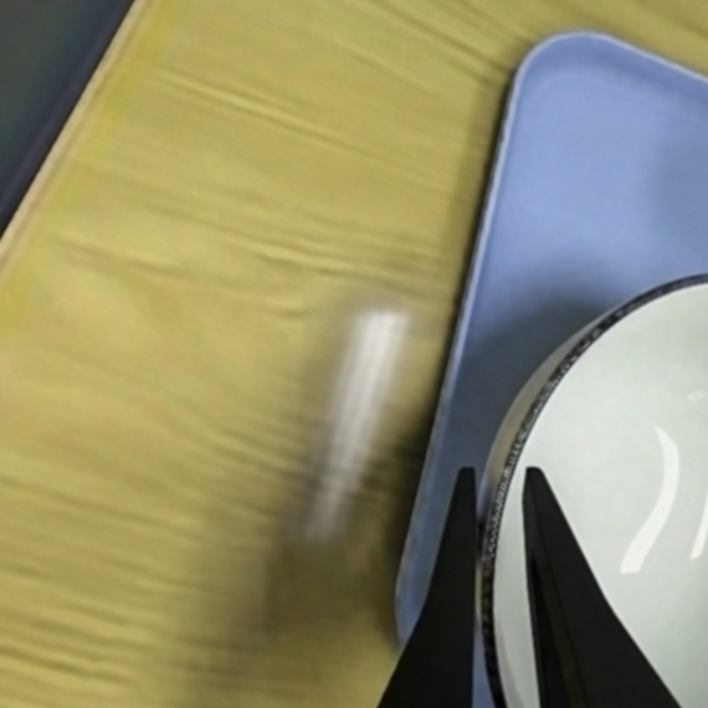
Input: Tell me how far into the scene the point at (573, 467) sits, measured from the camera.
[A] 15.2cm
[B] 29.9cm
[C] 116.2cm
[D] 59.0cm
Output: A
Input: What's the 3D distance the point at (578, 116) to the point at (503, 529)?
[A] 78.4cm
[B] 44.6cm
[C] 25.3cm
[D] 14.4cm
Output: D
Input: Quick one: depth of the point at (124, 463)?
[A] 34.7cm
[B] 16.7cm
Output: B
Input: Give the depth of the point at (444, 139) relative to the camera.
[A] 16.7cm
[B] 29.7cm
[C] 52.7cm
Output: A
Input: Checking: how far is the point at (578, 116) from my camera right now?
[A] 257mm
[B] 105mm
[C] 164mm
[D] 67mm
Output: C
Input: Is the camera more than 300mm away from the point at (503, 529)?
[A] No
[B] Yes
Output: A
